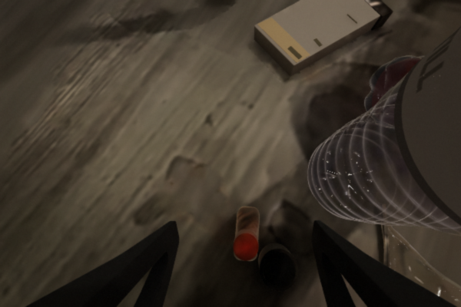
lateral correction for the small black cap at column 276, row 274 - 0.8in right.
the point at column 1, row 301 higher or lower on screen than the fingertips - Lower.
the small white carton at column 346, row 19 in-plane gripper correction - 3.3in right and 4.5in up.
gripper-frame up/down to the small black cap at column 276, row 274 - 1.7in down.
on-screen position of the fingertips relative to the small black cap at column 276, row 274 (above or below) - Above.
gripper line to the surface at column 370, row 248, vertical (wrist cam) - 1.6in down.
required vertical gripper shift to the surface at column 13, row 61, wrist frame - 3.2in up.
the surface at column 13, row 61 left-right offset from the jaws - 8.6in left.
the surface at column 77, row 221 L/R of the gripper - Left.
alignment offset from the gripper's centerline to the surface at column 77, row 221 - 5.0in left and 1.2in down.
